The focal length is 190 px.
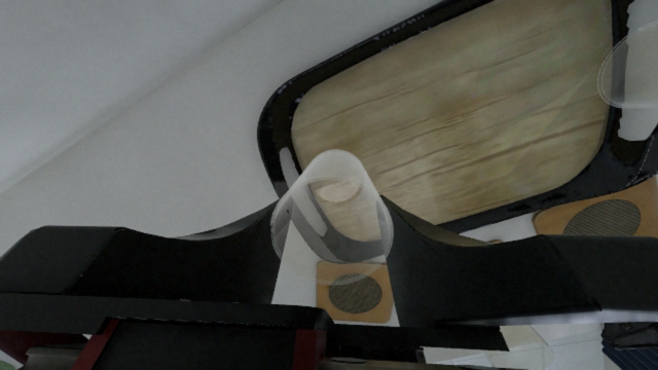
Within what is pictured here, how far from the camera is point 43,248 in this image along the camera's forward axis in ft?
0.11

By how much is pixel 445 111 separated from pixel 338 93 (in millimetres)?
140

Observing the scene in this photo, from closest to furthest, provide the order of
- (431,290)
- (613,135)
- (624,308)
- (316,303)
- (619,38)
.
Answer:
(624,308) < (431,290) < (619,38) < (613,135) < (316,303)

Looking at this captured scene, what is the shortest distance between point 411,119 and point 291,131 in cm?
16.2

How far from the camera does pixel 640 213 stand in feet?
0.92

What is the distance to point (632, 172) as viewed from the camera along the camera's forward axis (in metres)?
0.23

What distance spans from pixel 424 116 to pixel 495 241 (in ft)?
0.78

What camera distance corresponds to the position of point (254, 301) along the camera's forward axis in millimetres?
92

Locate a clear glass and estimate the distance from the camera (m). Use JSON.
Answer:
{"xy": [339, 192], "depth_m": 0.221}

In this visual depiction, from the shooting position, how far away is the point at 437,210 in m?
0.30

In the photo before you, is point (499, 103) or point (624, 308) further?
point (499, 103)

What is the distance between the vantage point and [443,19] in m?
0.21

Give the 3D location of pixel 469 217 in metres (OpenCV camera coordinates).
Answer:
(0.216, 0.050, 0.295)

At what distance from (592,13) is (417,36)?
0.596 ft

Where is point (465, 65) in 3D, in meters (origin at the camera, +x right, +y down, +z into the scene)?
(0.162, -0.143, 0.229)

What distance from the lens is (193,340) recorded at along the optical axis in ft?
0.09

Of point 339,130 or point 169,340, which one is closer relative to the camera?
point 169,340

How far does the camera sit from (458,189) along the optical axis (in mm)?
283
